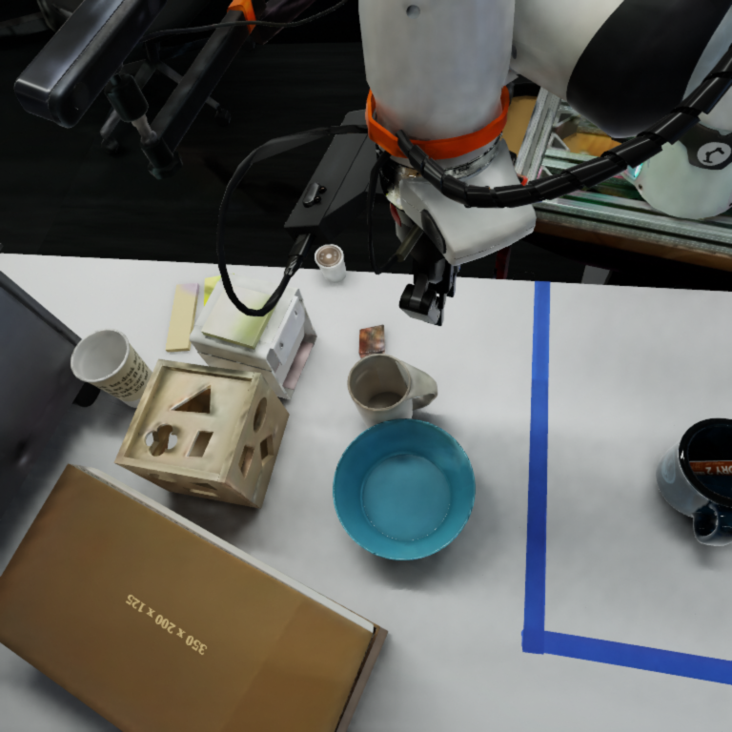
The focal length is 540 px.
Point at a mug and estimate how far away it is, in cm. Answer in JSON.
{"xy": [387, 386], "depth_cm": 78.4}
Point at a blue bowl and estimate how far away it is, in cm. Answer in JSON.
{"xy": [418, 468], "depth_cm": 74.1}
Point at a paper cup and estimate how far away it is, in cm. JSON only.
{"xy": [120, 372], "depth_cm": 73.9}
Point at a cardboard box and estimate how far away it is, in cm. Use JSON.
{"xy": [198, 637], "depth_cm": 54.5}
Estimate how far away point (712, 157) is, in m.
0.700
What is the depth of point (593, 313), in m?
0.818
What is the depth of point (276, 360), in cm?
79.7
